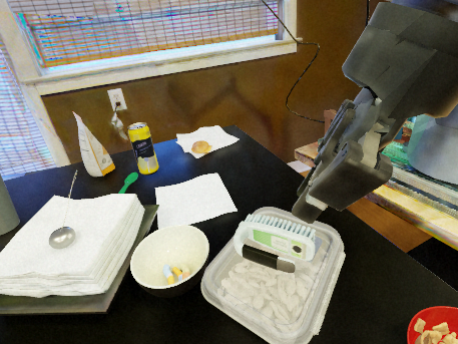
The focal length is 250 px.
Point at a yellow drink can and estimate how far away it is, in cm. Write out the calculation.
Location: (134, 132)
Opposite edges: (136, 123), (151, 174)
Apparent span = sqrt((151 - 136)^2 + (174 - 123)^2) = 53 px
True span ≈ 14.9 cm
Distance = focal length * true span / apparent span = 250 * 14.9 / 53 = 70.3 cm
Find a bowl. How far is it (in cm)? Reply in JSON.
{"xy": [193, 247], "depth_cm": 41.2}
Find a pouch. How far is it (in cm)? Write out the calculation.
Location: (95, 162)
Opposite edges: (72, 111), (104, 174)
Apparent span = sqrt((104 - 72)^2 + (174 - 111)^2) = 71 px
True span ≈ 20.2 cm
Distance = focal length * true span / apparent span = 250 * 20.2 / 71 = 71.1 cm
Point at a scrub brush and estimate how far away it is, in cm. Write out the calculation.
Location: (266, 228)
Opposite edges: (236, 230), (313, 255)
Apparent span = sqrt((313 - 236)^2 + (255 - 230)^2) = 81 px
True span ≈ 10.3 cm
Distance = focal length * true span / apparent span = 250 * 10.3 / 81 = 31.8 cm
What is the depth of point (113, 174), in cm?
74.9
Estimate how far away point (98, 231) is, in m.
0.398
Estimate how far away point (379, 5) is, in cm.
16.2
